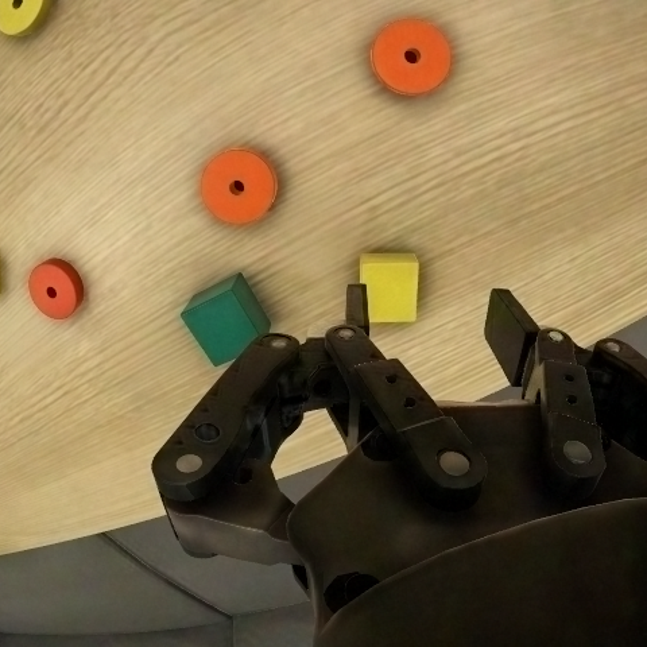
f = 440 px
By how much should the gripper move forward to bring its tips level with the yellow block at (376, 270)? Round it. 4 centimeters
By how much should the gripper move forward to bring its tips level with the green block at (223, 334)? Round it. 3 centimeters
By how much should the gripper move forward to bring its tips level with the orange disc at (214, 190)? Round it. 5 centimeters
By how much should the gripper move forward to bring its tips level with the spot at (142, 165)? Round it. 6 centimeters
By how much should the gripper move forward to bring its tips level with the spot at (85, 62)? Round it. 6 centimeters
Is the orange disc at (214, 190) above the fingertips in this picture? Yes
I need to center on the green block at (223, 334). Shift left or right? Left
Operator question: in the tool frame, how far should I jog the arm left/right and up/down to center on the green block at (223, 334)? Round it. 9 centimeters to the left and 3 centimeters down
